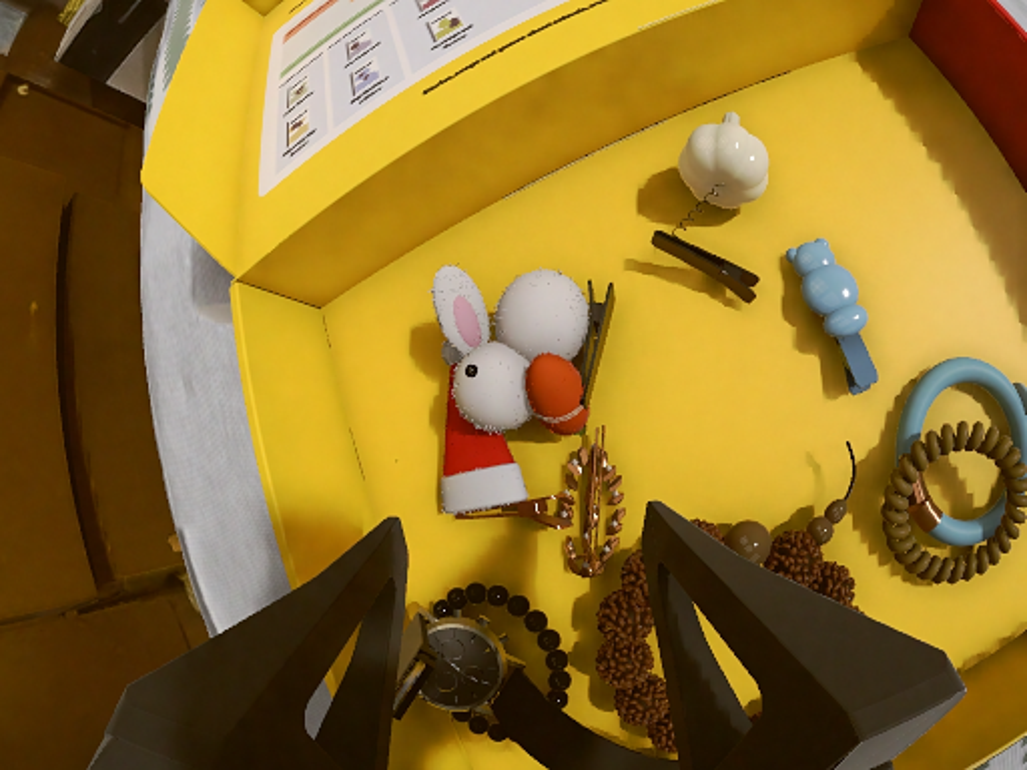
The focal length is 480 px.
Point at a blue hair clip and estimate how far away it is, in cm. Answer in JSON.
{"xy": [825, 289], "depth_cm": 13.6}
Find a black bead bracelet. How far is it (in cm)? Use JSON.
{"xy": [472, 594], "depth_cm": 17.3}
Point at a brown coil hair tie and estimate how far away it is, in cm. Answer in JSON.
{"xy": [905, 552], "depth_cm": 12.0}
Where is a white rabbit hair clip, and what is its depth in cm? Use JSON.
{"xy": [506, 377], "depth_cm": 15.2}
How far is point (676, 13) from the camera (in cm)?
11.9
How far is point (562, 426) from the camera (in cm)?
15.6
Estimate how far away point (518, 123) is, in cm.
15.5
